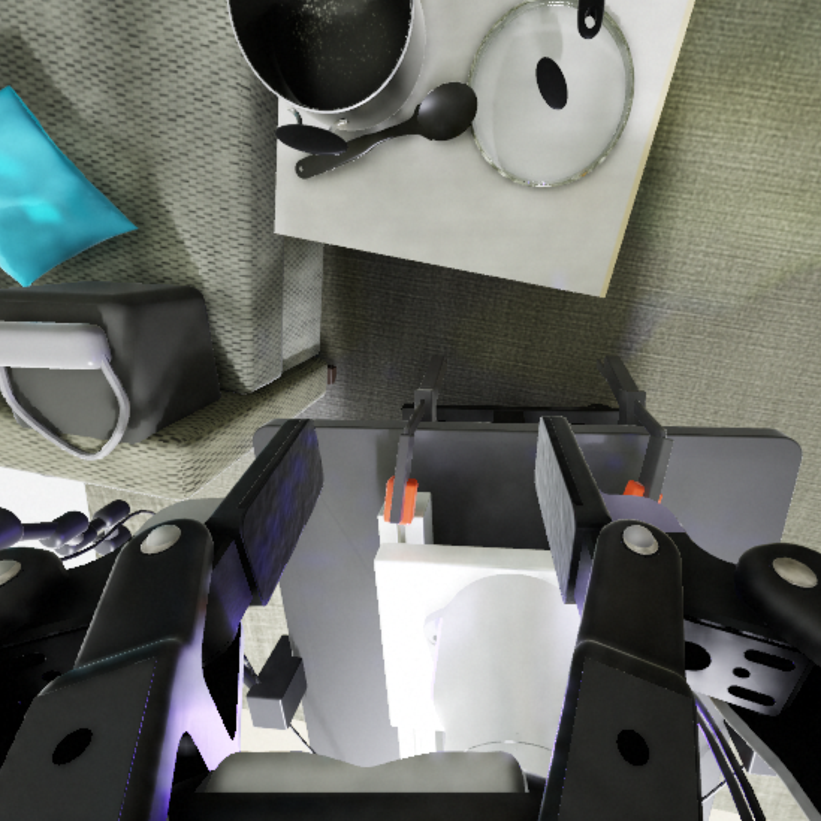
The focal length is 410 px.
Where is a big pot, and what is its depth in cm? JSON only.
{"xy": [349, 20], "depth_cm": 57.2}
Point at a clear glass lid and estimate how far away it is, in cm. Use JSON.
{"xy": [533, 81], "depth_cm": 55.0}
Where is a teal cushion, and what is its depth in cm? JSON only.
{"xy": [36, 234], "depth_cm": 64.3}
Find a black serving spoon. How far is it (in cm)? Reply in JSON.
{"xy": [456, 111], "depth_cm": 58.5}
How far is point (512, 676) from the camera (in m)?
0.323
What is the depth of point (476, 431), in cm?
45.9
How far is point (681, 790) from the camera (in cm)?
3.3
